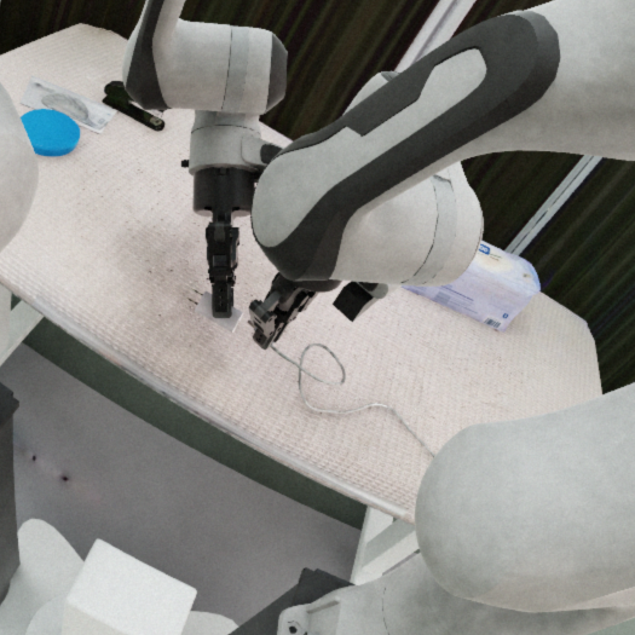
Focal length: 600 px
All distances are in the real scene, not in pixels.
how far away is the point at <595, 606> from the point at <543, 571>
7.2 centimetres
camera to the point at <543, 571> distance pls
24.8 centimetres
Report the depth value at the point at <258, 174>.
69.7 centimetres
